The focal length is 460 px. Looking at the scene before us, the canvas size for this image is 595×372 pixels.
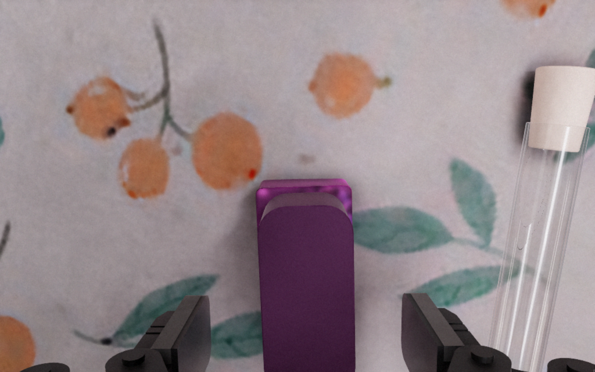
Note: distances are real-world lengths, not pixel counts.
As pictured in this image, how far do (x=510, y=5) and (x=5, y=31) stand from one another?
0.587 feet

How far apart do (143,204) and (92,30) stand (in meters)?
0.065

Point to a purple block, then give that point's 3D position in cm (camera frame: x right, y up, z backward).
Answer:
[304, 330], at (0.2, -4.4, -14.1)

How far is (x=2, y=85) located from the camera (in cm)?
17.0

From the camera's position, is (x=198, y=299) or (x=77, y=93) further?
(x=77, y=93)

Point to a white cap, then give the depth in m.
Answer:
[573, 90], 0.150 m

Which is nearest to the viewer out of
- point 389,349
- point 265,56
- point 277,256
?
point 277,256

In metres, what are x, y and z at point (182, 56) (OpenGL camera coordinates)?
(-0.041, 0.046, -0.165)

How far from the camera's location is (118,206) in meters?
0.174

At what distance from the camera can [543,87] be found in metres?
0.155

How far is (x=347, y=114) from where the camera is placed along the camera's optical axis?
0.557ft

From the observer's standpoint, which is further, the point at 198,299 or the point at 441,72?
the point at 441,72

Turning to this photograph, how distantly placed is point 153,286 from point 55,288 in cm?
3.8

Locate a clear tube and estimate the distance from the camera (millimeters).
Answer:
[547, 147], 154 millimeters

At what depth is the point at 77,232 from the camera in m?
0.177

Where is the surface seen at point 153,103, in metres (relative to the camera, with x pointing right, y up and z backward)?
(-0.052, 0.030, -0.168)

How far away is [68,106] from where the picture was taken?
0.169m

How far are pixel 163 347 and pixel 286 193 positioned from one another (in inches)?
2.49

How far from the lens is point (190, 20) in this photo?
16.3cm

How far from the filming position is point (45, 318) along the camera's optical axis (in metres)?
0.183
